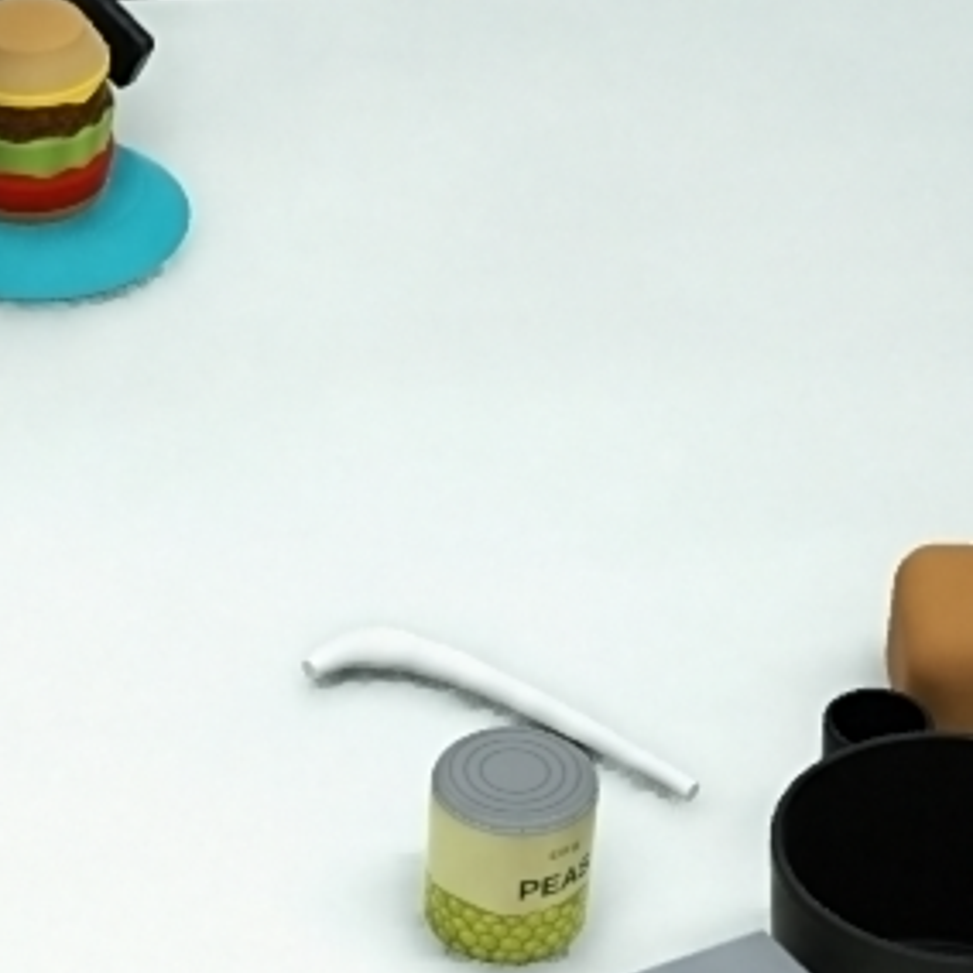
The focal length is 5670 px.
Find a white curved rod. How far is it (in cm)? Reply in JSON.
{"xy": [457, 666], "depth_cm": 159.9}
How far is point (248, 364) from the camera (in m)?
1.731
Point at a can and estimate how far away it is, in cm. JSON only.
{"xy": [515, 913], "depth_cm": 149.7}
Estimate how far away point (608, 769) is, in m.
1.576
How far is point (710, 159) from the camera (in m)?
1.814
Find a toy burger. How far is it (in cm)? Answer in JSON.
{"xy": [49, 107], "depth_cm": 173.8}
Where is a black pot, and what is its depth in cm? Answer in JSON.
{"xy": [892, 865], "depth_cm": 149.6}
